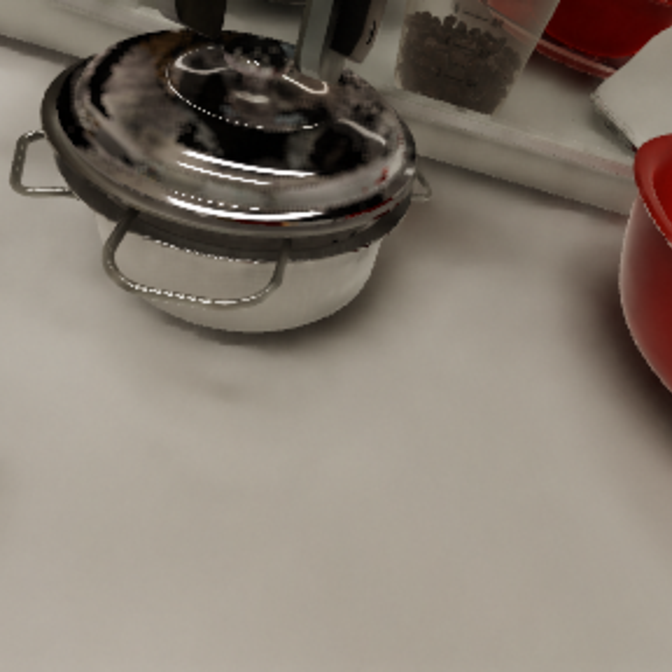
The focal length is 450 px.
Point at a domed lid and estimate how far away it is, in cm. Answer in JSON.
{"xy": [176, 152], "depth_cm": 10.1}
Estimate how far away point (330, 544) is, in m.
0.106
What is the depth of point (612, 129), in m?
0.317
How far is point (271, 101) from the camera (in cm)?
12.3
